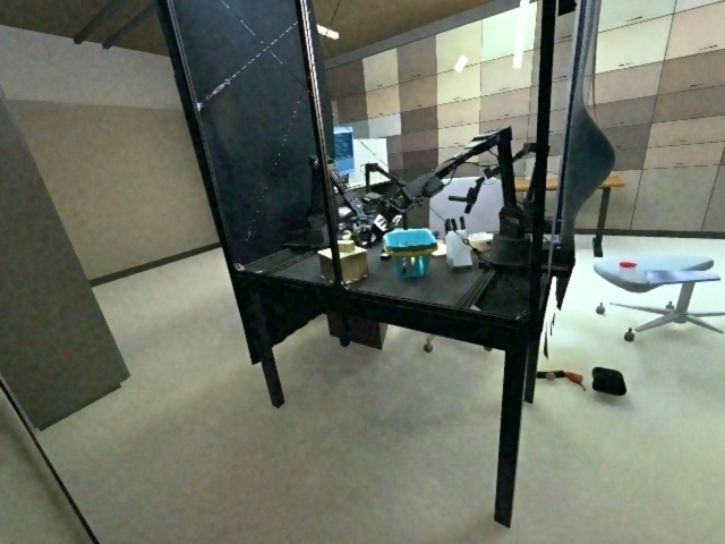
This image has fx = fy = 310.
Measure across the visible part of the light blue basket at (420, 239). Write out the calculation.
Actual size ≈ 15.5 cm
Edge pixels: (391, 254), (435, 251)
Apparent size = √((435 - 391)² + (254 - 251)²) = 44 px
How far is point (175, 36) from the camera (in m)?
1.078
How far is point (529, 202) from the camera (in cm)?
143.9
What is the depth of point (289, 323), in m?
1.788
